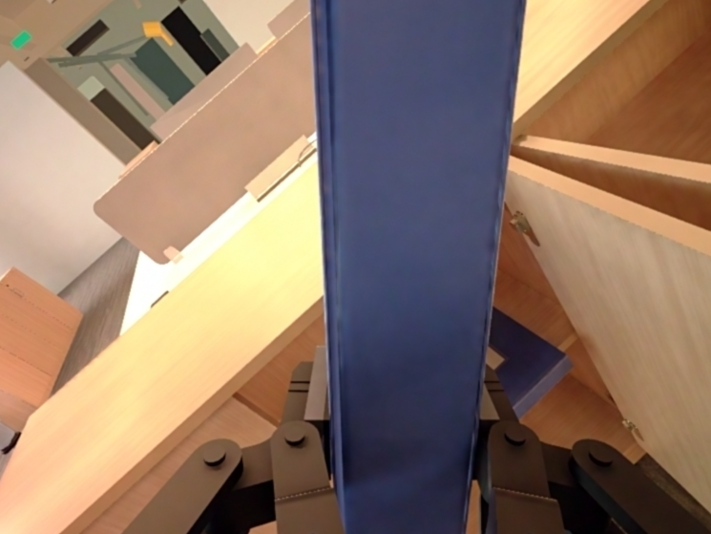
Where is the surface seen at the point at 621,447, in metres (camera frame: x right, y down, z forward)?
(0.585, 0.397, 0.950)

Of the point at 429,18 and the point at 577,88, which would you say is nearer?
the point at 429,18

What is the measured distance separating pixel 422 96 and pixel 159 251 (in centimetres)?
157.0

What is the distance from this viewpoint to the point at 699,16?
1.051m

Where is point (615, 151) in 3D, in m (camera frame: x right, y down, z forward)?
(0.244, -0.109, 0.405)

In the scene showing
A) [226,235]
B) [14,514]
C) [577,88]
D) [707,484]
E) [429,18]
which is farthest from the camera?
[226,235]

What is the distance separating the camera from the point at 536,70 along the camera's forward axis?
0.564 meters

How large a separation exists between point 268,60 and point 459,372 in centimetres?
149.3

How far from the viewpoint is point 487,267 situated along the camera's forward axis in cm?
9.1

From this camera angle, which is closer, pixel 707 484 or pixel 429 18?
pixel 429 18

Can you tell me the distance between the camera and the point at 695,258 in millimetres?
301

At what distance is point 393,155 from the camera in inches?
3.22

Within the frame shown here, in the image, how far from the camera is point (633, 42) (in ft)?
3.314

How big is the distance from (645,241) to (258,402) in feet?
2.869

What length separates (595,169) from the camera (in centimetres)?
42.4

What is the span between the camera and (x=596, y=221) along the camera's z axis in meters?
0.390

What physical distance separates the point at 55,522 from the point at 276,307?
14.19 inches

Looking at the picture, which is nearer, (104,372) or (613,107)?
(104,372)

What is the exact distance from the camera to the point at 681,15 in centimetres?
103.2

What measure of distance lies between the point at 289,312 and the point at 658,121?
0.951m

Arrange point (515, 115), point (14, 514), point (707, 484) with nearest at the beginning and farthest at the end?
point (515, 115)
point (14, 514)
point (707, 484)

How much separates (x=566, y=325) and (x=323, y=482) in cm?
76.5

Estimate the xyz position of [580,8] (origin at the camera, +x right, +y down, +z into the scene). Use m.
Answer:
(0.320, -0.368, 0.611)
